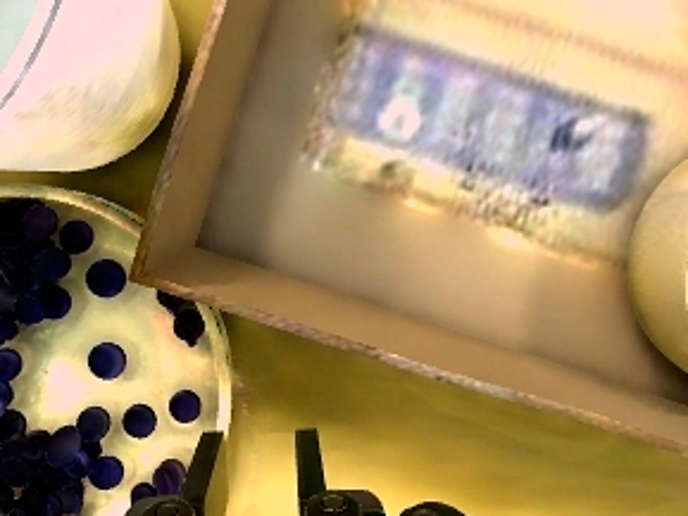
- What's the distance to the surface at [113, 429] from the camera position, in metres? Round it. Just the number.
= 0.24
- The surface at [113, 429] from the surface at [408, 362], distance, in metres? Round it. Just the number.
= 0.15
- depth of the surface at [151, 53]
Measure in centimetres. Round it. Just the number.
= 17
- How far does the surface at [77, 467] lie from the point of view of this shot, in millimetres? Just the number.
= 231
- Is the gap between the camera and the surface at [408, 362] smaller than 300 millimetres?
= Yes
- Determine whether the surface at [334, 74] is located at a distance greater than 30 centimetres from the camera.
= No
